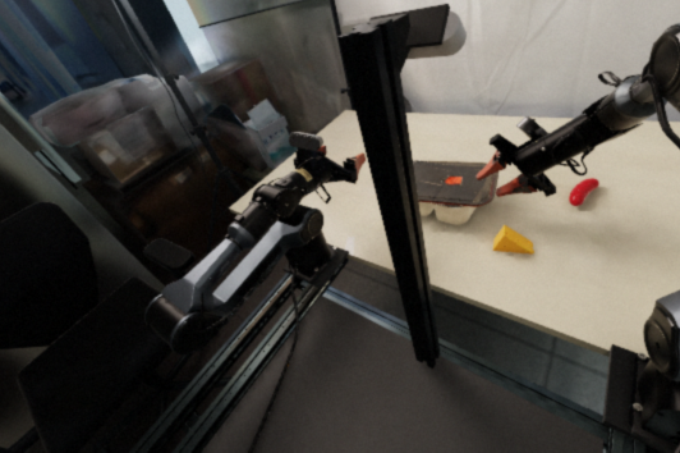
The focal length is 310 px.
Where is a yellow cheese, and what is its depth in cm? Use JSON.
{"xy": [508, 238], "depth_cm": 60.6}
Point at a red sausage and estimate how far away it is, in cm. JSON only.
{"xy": [574, 197], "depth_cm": 66.1}
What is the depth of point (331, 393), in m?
0.526
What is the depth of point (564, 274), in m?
0.563
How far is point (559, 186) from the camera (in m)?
0.729
